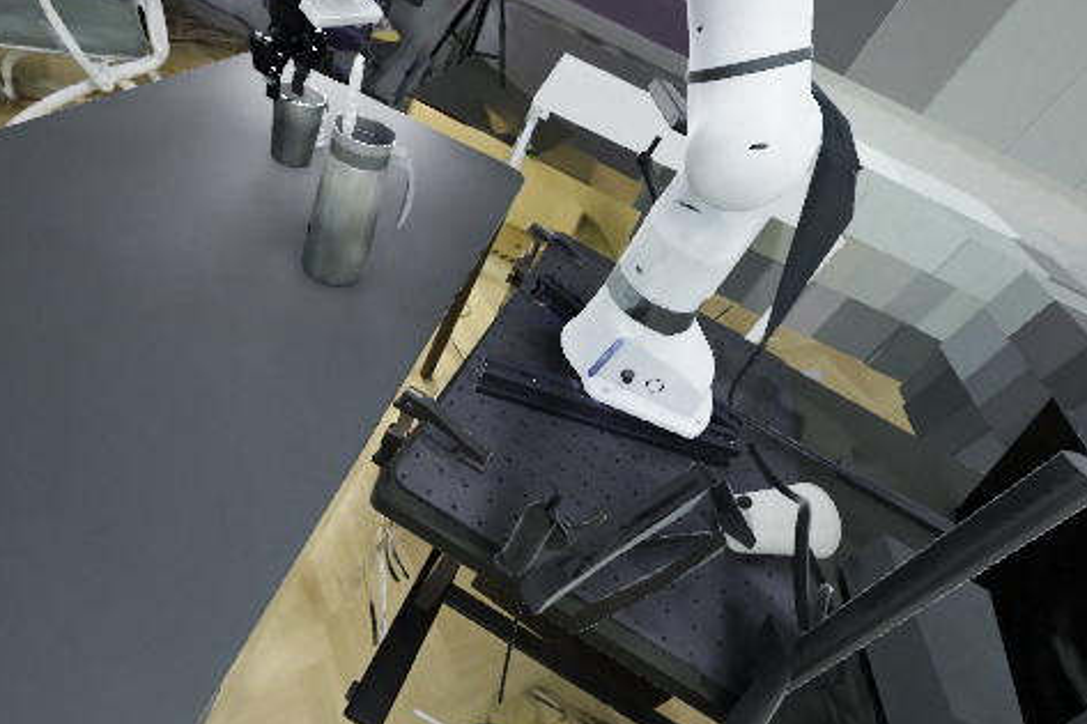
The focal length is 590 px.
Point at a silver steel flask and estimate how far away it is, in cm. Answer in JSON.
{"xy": [378, 150], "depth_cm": 73.1}
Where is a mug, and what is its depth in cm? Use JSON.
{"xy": [290, 106], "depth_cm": 96.4}
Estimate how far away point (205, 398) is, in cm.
64.5
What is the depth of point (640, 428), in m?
0.77
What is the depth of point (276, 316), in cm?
77.2
